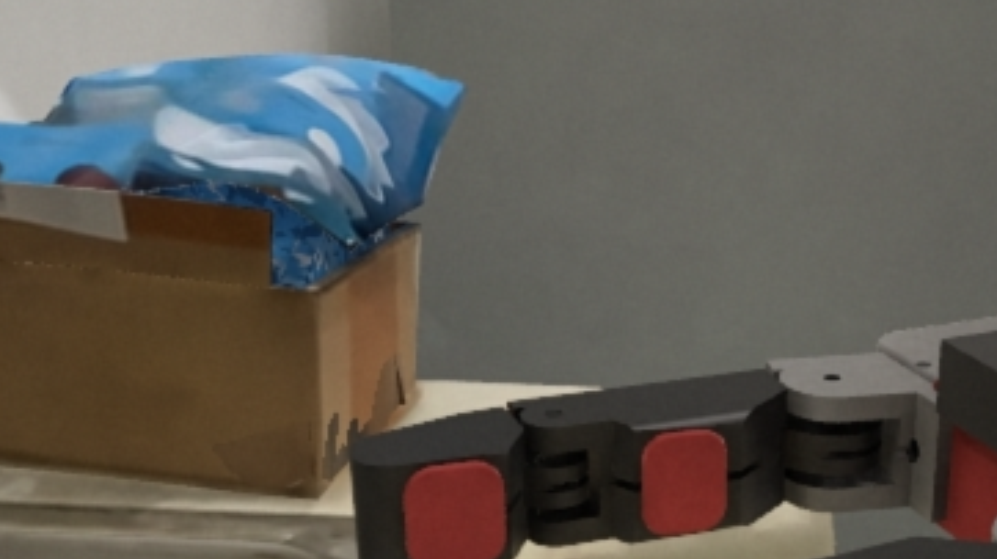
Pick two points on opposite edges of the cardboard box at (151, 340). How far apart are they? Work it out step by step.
Actual span ≈ 11.2 cm
Edge pixels: (137, 478), (167, 195)
Span in pixels = √((167 − 137)² + (478 − 195)²) = 285 px
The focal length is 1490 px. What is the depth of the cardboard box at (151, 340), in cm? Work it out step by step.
Depth = focal length × actual span / span in pixels = 1490 × 11.2 / 285 = 58.6 cm
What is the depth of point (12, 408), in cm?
57.7
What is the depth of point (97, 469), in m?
0.578
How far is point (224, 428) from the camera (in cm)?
55.4
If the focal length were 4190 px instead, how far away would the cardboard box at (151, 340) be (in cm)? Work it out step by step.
Depth = focal length × actual span / span in pixels = 4190 × 11.2 / 285 = 164.7 cm
